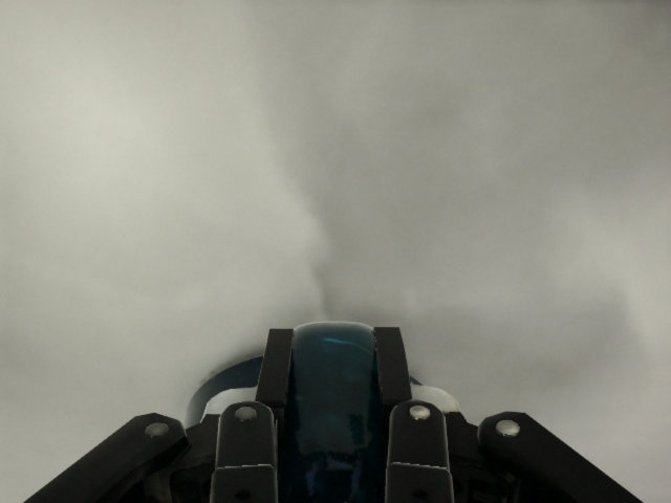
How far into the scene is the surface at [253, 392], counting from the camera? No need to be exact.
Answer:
It's 0.16 meters away.
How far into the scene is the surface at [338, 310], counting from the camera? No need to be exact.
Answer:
It's 0.21 meters away.
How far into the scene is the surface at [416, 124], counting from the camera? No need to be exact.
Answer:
It's 0.16 meters away.
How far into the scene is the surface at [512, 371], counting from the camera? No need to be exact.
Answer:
It's 0.23 meters away.
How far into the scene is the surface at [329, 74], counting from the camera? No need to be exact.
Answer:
It's 0.15 meters away.
